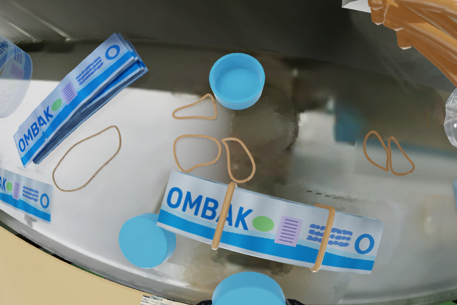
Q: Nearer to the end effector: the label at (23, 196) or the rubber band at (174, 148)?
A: the rubber band
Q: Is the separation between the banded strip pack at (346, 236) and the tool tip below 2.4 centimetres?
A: no
